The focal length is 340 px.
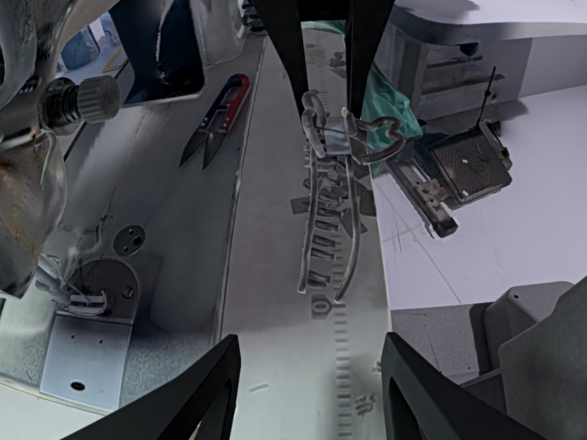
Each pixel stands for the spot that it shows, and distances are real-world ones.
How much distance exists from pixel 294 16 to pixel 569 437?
1.191ft

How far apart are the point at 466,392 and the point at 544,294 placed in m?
0.689

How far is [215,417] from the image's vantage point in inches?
3.50

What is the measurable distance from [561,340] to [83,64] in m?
0.641

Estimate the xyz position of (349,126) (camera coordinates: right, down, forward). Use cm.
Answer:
(2.2, -3.8, 13.3)

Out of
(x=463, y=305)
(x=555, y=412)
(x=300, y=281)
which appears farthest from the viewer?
(x=463, y=305)

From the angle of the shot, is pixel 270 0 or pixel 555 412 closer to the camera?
pixel 270 0

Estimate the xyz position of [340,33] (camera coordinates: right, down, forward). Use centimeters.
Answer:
(5.7, -22.7, 37.4)

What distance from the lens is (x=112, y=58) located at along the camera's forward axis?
0.385 meters

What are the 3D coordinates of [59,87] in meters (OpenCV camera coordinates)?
(-0.089, -0.051, 0.103)

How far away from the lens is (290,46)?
146mm

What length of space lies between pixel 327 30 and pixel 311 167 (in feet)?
1.033

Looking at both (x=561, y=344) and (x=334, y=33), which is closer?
(x=561, y=344)

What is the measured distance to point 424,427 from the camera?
61mm

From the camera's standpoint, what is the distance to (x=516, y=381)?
0.922ft

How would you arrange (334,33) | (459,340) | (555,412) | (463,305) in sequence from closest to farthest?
(555,412)
(334,33)
(459,340)
(463,305)

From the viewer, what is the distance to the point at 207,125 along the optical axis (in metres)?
0.273

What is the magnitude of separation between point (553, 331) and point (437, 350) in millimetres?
432

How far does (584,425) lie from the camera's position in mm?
166

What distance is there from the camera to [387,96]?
19.34 inches

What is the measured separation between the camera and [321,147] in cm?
13.9

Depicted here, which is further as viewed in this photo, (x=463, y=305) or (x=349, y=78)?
(x=463, y=305)

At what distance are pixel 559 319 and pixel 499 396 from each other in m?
0.172
